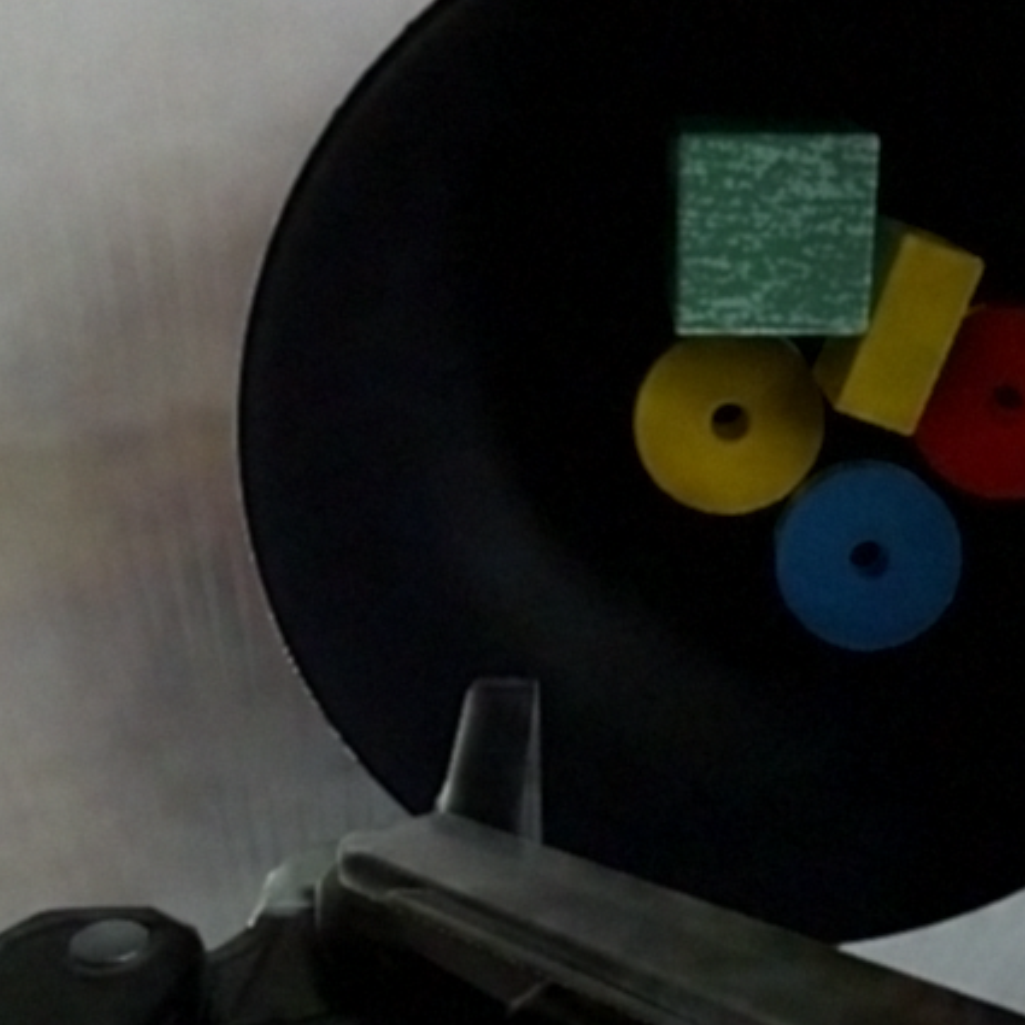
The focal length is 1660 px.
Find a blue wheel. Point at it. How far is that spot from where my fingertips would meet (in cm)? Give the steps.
Where the fingertips would meet: pixel (951, 721), depth ≈ 17.4 cm
Blue wheel: pixel (818, 543), depth ≈ 31.2 cm
Forward = object depth − fingertip depth = 31.2 − 17.4 = 13.8 cm
Right of the fingertips ≈ 0.0 cm
Down from the fingertips ≈ -2.5 cm
Total distance = √(forward² + right² + down²) = √(13.8² + 0.0² + (-2.5)²) = 14.0 cm
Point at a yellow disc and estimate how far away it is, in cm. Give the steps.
Pixel: (666, 435)
Edge pixels: (631, 418), (824, 426)
Size in pixels = √((824 − 631)² + (426 − 418)²) = 193 px
Physical size ≈ 3.5 cm
Distance = focal length × physical size ÷ size in pixels = 1660 × 3.5 ÷ 193 = 30.1 cm
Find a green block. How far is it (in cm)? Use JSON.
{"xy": [794, 194], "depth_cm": 27.1}
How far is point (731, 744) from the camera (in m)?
0.324
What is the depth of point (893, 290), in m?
0.282
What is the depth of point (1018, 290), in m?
0.311
